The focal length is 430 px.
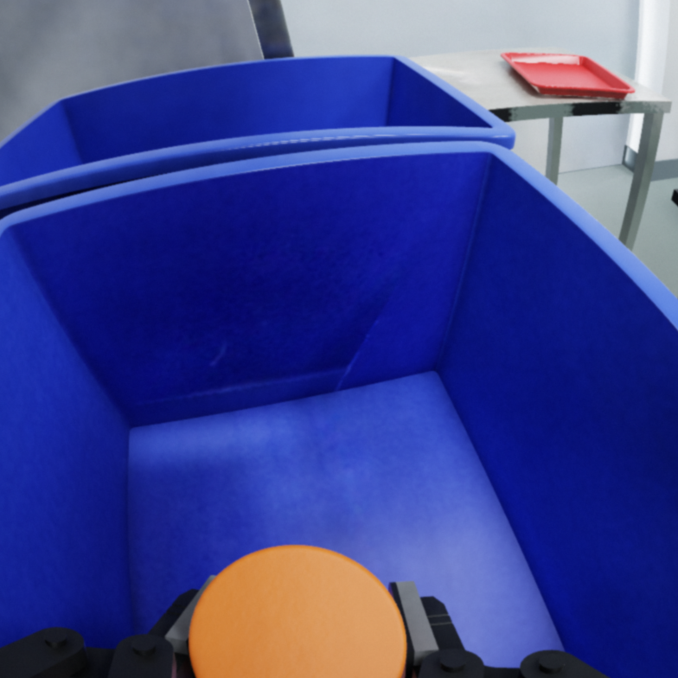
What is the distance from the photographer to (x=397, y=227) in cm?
29.3

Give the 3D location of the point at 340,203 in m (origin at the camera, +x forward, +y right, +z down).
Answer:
(0.271, 0.001, -0.088)

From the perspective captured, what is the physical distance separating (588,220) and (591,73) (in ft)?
3.431

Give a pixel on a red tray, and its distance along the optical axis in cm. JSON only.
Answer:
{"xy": [581, 73], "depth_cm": 84.8}

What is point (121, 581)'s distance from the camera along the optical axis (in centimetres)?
25.4

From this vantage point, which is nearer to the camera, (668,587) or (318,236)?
(668,587)

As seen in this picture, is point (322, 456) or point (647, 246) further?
point (647, 246)

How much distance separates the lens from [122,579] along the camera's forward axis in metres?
0.256

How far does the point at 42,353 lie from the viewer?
243 millimetres

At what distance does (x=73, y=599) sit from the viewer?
0.624ft

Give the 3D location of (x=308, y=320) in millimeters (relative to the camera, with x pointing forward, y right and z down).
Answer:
(329, -23, -14)

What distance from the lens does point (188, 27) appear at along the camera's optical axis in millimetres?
529

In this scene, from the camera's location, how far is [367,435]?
36.0 centimetres

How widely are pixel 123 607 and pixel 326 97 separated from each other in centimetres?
63.0

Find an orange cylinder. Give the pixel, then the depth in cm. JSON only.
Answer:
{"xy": [254, 626], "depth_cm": 7.2}

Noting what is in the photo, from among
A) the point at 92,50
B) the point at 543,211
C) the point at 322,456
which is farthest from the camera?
the point at 92,50

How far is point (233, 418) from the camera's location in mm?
372

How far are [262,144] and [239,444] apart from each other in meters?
0.239

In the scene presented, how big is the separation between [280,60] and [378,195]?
0.378m
